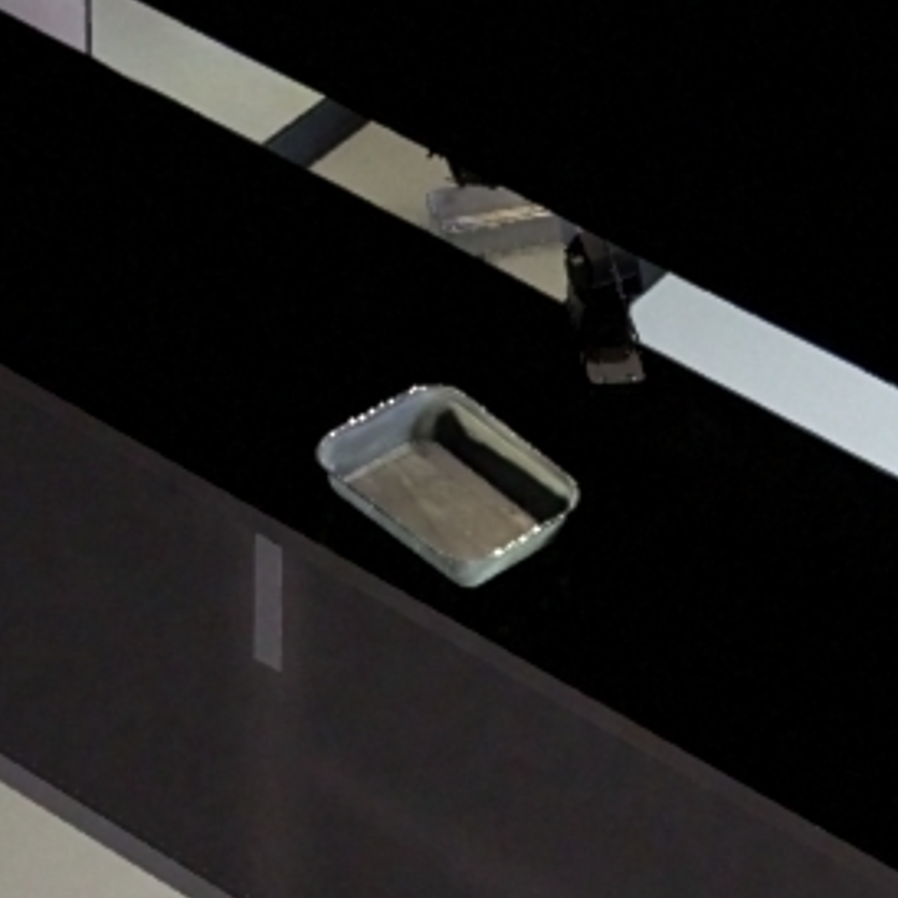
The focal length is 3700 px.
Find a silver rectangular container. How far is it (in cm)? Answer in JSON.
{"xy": [447, 440], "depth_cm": 462.8}
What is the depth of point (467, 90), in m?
3.887
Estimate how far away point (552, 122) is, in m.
3.839
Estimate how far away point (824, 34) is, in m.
3.544
